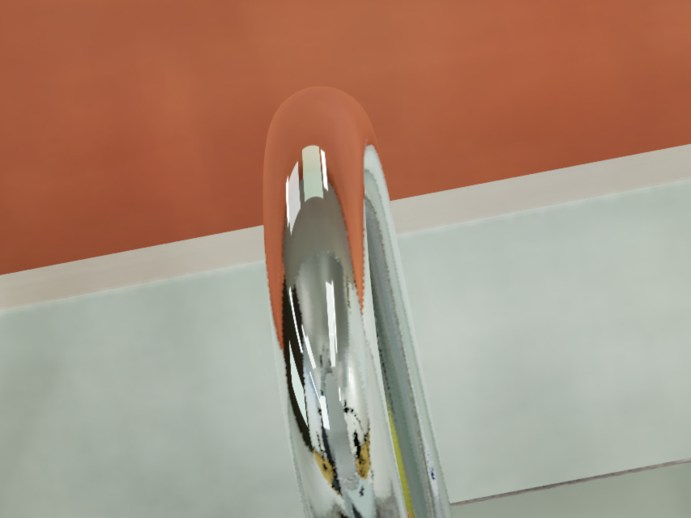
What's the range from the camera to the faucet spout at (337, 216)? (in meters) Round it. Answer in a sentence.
Relative to the camera, the faucet spout at (337, 216) sits at a depth of 0.54 meters.

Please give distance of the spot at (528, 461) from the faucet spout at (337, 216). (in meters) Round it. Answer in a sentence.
The direct distance between the spot at (528, 461) and the faucet spout at (337, 216) works out to 0.27 meters.

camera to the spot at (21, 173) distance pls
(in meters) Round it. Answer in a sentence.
The camera sees the spot at (21, 173) at a depth of 0.73 meters.

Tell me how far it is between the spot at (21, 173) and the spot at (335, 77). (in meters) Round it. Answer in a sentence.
A string stretched from the spot at (21, 173) to the spot at (335, 77) would measure 0.09 meters.

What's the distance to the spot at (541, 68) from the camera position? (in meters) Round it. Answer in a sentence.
Judging by eye, the spot at (541, 68) is 0.73 meters from the camera.

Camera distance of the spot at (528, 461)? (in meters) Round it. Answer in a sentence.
Seen from the camera, the spot at (528, 461) lies at a depth of 0.80 meters.

